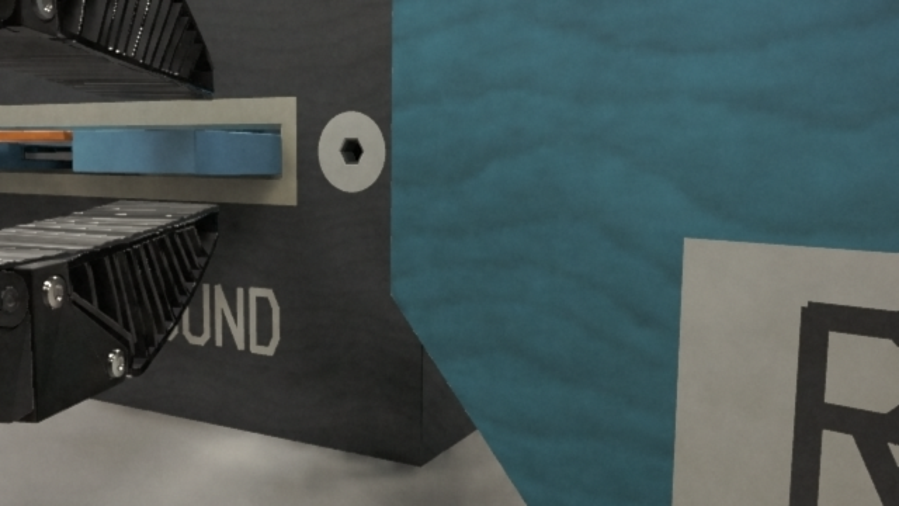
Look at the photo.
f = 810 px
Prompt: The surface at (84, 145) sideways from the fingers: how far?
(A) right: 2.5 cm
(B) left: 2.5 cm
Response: B

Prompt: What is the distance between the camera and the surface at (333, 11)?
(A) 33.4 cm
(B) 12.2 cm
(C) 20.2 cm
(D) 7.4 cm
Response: C

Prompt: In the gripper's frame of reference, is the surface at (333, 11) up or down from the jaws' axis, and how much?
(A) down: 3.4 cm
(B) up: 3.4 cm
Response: B

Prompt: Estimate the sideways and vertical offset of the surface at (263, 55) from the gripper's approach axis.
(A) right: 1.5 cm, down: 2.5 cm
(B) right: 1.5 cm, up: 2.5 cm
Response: B

